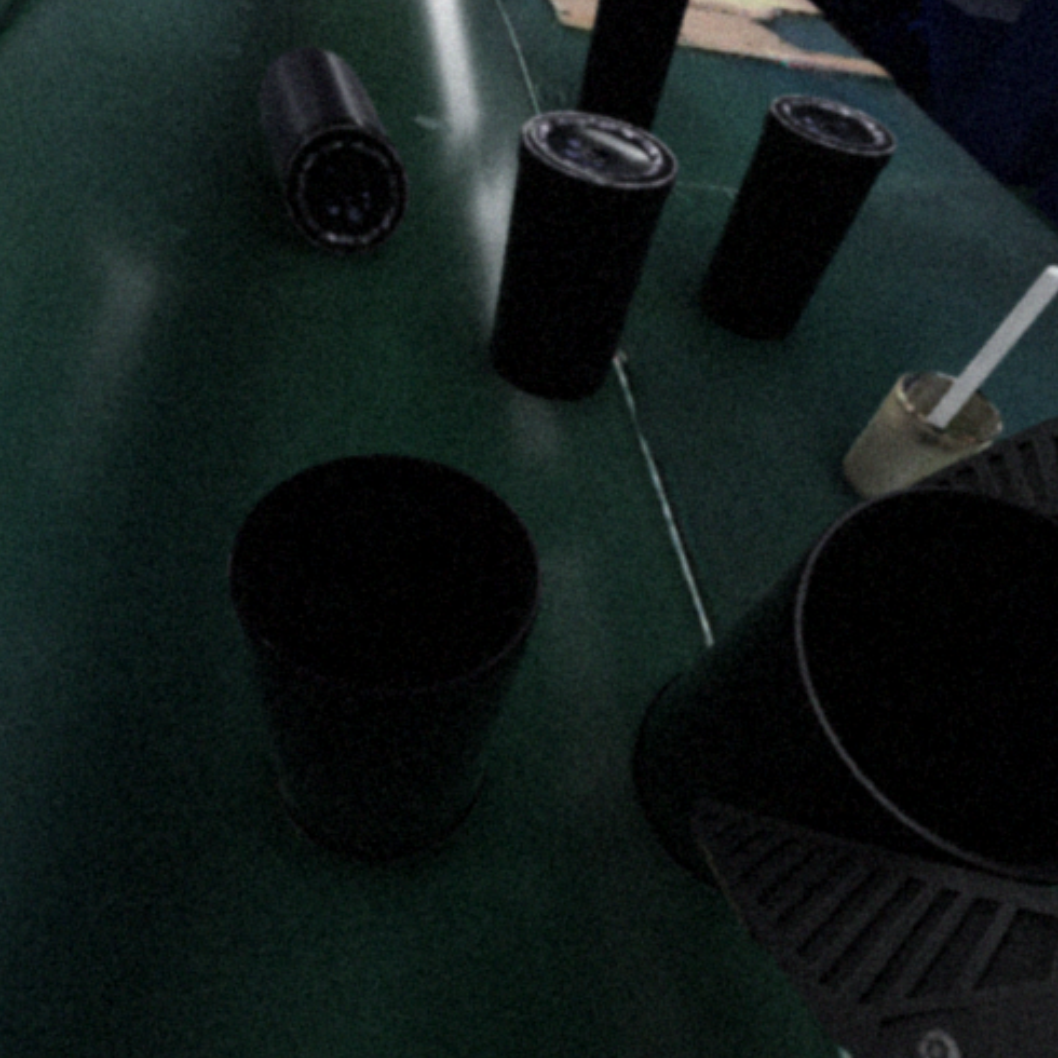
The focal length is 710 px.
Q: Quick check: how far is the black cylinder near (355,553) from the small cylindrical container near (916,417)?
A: Approx. 246 mm.
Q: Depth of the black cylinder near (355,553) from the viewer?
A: Approx. 179 mm.
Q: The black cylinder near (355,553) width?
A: Approx. 55 mm.
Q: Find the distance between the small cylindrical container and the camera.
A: Approx. 294 mm.
